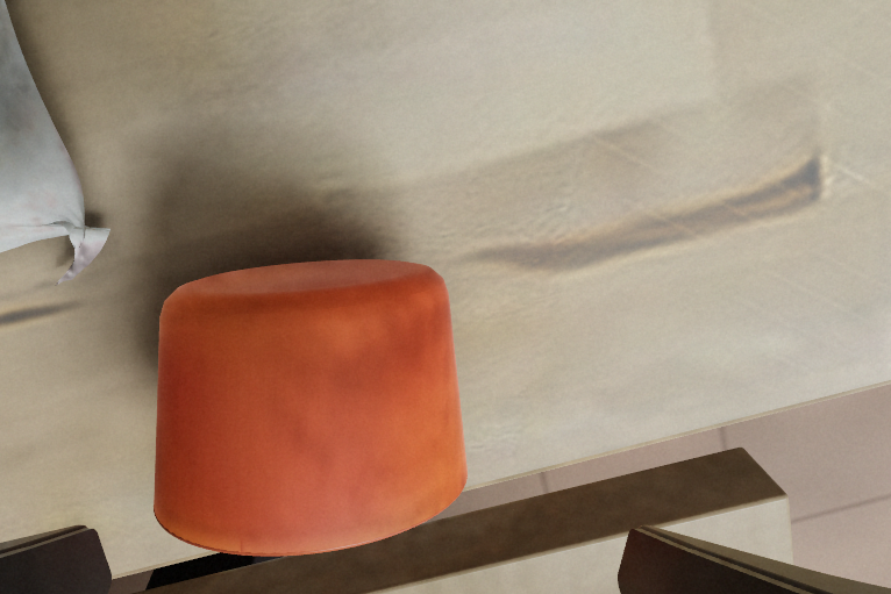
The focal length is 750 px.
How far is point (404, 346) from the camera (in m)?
0.147
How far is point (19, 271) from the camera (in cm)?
19.8
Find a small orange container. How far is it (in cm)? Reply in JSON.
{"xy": [354, 371], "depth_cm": 14.2}
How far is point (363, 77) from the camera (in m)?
0.184
